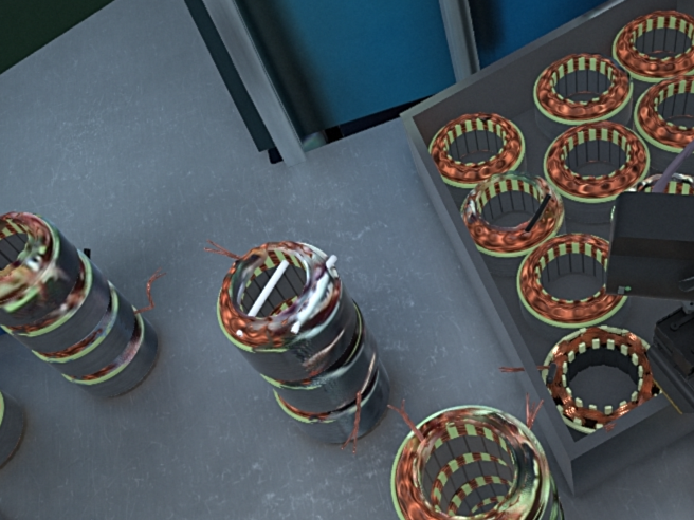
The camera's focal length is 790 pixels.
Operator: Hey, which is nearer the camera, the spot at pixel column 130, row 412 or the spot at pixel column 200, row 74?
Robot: the spot at pixel column 130, row 412
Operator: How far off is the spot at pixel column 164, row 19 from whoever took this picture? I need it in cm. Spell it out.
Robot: one hundred thirty-six centimetres
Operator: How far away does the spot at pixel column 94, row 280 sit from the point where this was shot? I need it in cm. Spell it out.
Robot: eighty-five centimetres
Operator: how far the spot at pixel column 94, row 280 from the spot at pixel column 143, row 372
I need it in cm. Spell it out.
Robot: fifteen centimetres
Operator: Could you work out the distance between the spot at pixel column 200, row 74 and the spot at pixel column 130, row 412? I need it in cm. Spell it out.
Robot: fifty-seven centimetres
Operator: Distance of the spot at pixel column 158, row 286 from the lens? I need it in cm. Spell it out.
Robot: one hundred three centimetres
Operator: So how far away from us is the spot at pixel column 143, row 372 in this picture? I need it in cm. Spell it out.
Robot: ninety-four centimetres
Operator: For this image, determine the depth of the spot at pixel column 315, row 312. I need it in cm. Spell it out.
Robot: sixty-six centimetres
